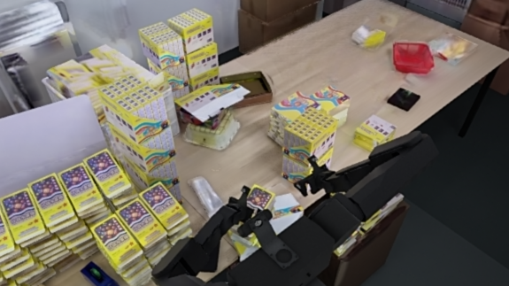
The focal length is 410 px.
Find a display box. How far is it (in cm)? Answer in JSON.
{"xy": [143, 121], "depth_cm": 149.1}
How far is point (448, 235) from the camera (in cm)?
266.0
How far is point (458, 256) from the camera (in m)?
2.558
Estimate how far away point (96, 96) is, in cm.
191.1
